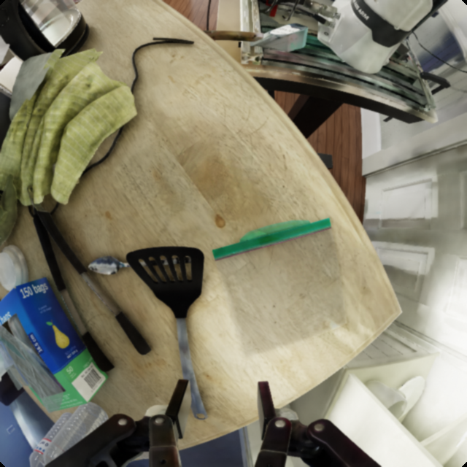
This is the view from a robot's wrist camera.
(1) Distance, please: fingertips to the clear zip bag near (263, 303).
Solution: 6.8in
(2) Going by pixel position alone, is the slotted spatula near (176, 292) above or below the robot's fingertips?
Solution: above
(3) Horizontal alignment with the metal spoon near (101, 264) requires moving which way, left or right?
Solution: left
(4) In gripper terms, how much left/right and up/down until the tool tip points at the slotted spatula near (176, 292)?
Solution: left 2.7in; up 1.2in
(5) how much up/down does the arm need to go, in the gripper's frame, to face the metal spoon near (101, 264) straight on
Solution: up 2.5in
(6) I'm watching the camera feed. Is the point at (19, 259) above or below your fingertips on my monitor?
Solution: above
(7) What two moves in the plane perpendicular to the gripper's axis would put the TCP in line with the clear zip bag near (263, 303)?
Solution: right 1.9in; up 0.5in
